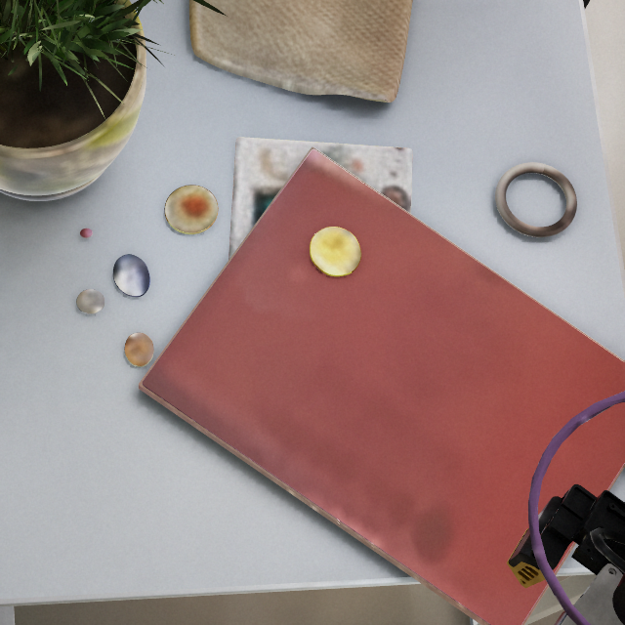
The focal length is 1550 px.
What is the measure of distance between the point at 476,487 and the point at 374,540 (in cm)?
9.7

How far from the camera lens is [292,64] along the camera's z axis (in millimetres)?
1375

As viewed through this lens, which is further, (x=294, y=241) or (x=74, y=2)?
(x=294, y=241)

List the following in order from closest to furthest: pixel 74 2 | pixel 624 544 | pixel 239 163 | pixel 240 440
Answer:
pixel 624 544
pixel 74 2
pixel 240 440
pixel 239 163

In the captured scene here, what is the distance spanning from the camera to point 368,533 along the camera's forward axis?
126.0cm

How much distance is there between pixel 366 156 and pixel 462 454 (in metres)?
0.28

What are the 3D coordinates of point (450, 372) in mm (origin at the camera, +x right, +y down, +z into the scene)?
(117, 51, 1309)

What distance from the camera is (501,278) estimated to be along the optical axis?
4.397ft

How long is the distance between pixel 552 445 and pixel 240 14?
1.961 feet

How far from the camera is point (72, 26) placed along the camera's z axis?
3.573 ft

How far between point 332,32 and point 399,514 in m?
0.43

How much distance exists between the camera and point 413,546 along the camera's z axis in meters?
1.26

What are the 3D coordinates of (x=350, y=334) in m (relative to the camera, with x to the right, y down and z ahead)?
(0.032, 0.019, 1.308)

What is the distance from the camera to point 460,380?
4.293 feet

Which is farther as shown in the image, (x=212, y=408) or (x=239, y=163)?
(x=239, y=163)

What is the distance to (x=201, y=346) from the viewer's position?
1.29m

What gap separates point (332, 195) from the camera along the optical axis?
52.91 inches
